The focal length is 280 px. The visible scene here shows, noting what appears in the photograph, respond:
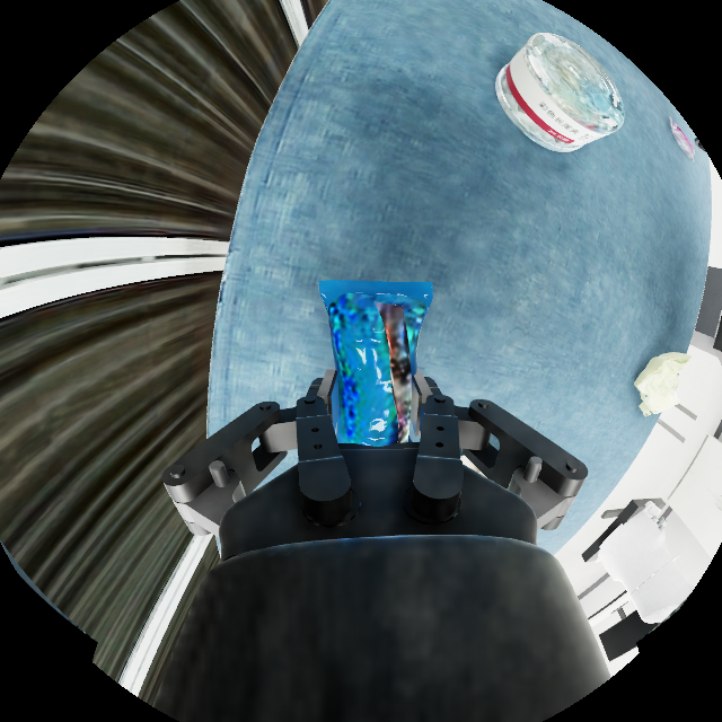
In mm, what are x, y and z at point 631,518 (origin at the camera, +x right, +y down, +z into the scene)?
(533, 311, 296)

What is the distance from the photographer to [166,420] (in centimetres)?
32.0

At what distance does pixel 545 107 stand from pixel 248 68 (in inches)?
15.48

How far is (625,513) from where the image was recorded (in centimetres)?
30.9

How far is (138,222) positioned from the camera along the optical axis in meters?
0.197

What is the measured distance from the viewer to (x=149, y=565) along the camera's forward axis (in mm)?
243

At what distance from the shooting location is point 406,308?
0.140m

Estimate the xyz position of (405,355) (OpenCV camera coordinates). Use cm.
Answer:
(2.1, -0.2, 13.2)

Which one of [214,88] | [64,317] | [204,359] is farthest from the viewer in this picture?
[204,359]

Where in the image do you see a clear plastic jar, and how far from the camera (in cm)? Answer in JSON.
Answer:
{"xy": [569, 124], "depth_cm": 10.7}

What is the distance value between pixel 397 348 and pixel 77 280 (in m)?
0.268

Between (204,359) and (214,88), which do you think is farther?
(204,359)

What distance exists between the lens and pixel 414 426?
13.1 cm

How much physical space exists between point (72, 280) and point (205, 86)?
265 millimetres

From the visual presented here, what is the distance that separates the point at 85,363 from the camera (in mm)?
173

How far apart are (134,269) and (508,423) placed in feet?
1.106

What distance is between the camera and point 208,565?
0.426 metres

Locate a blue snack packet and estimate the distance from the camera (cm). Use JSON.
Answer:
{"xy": [381, 415], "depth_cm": 14.6}

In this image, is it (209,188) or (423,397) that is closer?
(423,397)

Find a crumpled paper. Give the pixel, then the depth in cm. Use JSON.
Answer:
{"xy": [651, 385], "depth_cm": 19.8}
